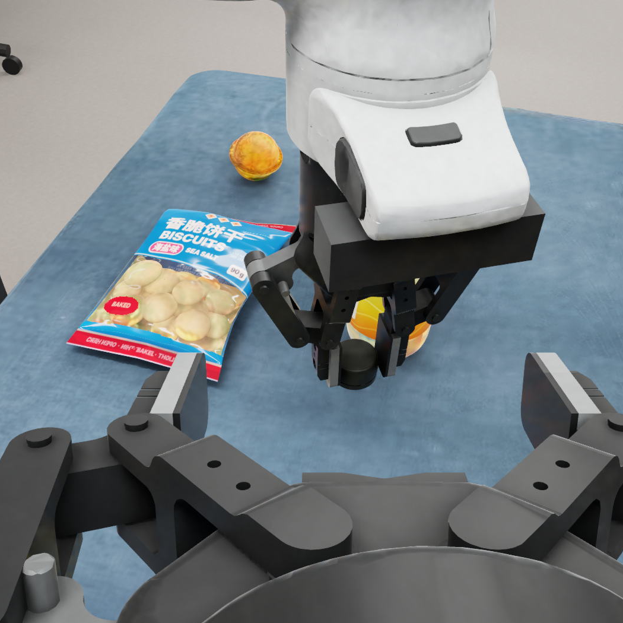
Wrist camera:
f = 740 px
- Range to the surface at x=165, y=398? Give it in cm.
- About 17.0 cm
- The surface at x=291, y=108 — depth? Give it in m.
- About 0.319 m
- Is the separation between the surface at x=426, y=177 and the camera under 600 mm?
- Yes
